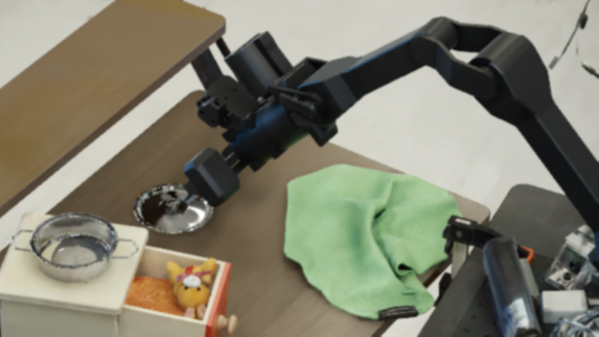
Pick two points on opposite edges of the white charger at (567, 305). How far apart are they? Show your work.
Real size ≈ 5.3 cm
Edges: (540, 307), (587, 305)
Size in the image = √((587 - 540)² + (307 - 305)²) = 47 px
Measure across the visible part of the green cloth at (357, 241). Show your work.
Real size ≈ 20.0 cm
Edges: (285, 230), (449, 256)
Size in the image = √((449 - 285)² + (256 - 230)²) = 166 px
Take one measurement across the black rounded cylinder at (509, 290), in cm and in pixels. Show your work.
Real size ≈ 4.9 cm
Edges: (493, 295), (535, 283)
Size in the image = √((535 - 493)² + (295 - 283)²) = 44 px
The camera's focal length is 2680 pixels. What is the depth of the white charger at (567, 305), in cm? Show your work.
Distance from the camera = focal length × real size / size in the image = 2680 × 5.3 / 47 = 302.2 cm
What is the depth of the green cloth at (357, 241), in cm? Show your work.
Distance from the camera = focal length × real size / size in the image = 2680 × 20.0 / 166 = 322.9 cm
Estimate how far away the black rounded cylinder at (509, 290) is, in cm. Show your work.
Distance from the camera = focal length × real size / size in the image = 2680 × 4.9 / 44 = 298.5 cm
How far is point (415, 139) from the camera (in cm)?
459.4
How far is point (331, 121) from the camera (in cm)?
305.5
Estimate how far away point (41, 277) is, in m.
3.019
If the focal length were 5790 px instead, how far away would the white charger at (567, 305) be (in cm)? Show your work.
Distance from the camera = focal length × real size / size in the image = 5790 × 5.3 / 47 = 652.9 cm
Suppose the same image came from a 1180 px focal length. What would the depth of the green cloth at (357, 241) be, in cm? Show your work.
Distance from the camera = focal length × real size / size in the image = 1180 × 20.0 / 166 = 142.2 cm
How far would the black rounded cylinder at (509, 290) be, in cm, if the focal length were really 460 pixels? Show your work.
Distance from the camera = focal length × real size / size in the image = 460 × 4.9 / 44 = 51.2 cm
